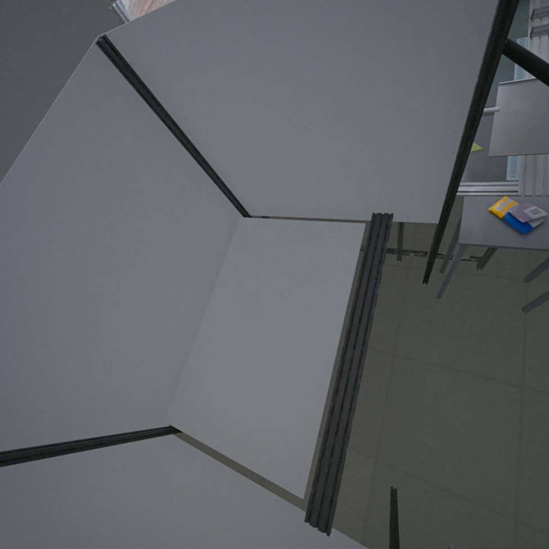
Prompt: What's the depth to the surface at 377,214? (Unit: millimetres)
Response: Around 1241 millimeters.

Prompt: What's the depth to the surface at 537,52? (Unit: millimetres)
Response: Around 1250 millimeters.

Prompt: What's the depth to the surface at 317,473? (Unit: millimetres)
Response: Around 949 millimeters.

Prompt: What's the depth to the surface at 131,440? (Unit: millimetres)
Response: Around 1081 millimeters.

